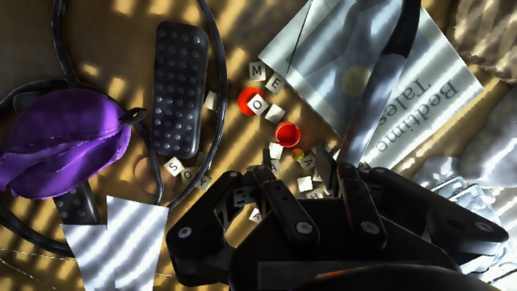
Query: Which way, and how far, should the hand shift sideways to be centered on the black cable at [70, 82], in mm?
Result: Left: 248 mm
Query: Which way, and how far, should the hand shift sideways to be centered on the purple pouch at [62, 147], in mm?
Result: Left: 239 mm
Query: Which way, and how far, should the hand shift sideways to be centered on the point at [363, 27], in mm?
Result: Right: 74 mm
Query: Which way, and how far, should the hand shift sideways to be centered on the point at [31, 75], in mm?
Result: Left: 305 mm
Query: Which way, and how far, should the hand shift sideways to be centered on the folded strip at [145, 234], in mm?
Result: Left: 188 mm
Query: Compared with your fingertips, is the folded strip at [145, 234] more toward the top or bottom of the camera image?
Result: Bottom
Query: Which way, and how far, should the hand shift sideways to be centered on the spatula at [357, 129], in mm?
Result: Right: 72 mm
